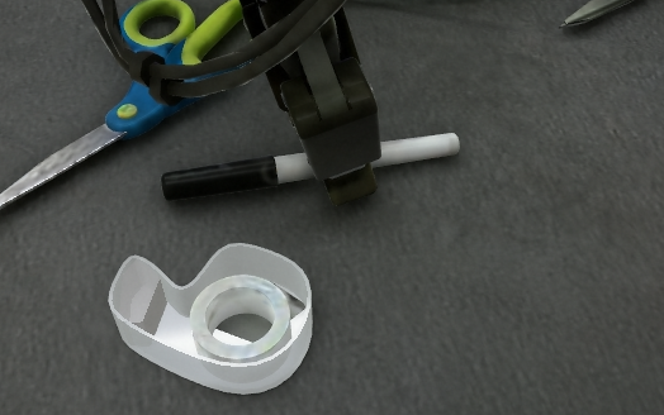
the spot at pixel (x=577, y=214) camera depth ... 14.1 inches
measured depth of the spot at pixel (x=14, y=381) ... 12.1 inches
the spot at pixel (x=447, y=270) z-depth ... 13.3 inches
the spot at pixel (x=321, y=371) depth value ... 12.2 inches
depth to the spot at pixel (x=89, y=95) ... 16.3 inches
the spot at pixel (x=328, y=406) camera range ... 11.8 inches
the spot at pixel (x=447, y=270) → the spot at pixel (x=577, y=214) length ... 2.6 inches
